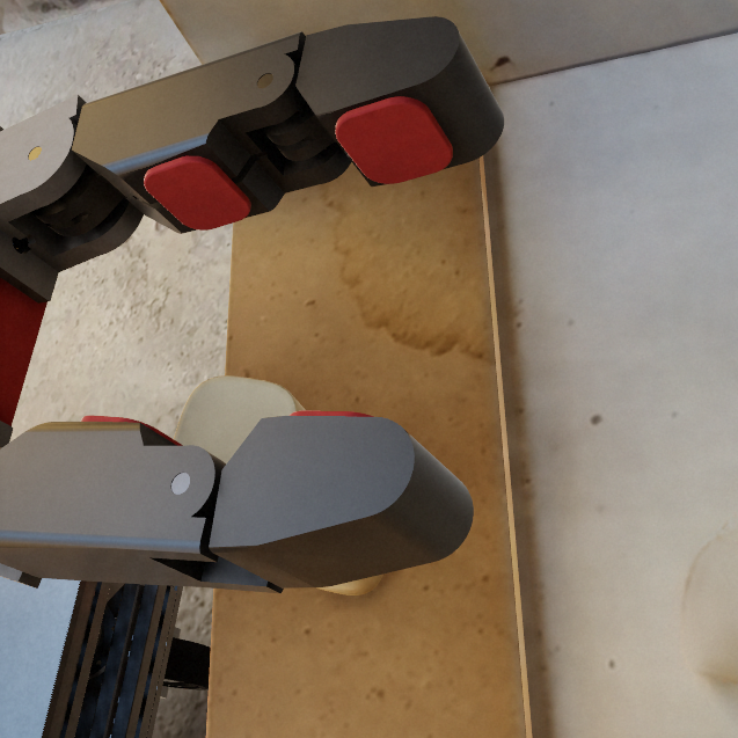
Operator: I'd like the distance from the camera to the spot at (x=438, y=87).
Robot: 28.9 cm.
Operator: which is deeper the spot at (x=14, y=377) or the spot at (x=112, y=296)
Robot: The spot at (x=112, y=296).
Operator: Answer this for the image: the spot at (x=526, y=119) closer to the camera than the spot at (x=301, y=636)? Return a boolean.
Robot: False
